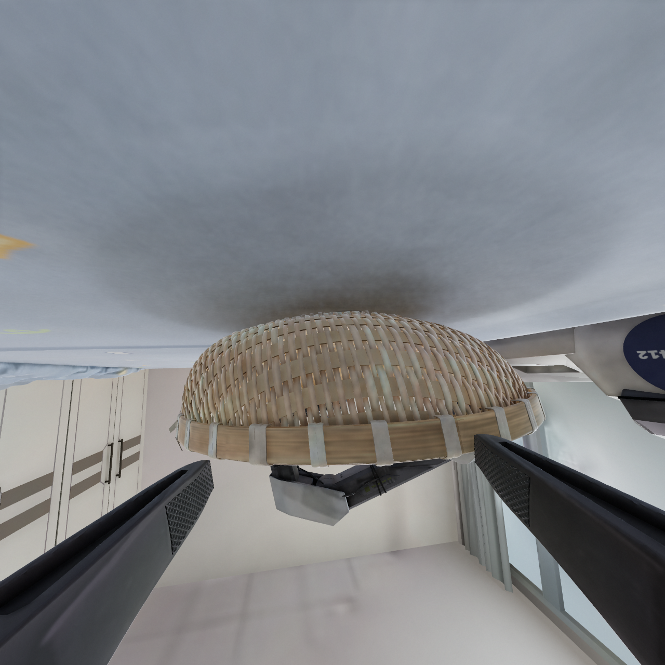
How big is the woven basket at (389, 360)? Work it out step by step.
Real size ≈ 19.4 cm
Edges: (182, 393), (524, 384)
Size in pixels = √((524 - 182)² + (393 - 384)²) = 342 px
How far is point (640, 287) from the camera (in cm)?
16.7
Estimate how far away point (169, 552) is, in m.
0.067
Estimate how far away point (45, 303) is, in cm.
15.6
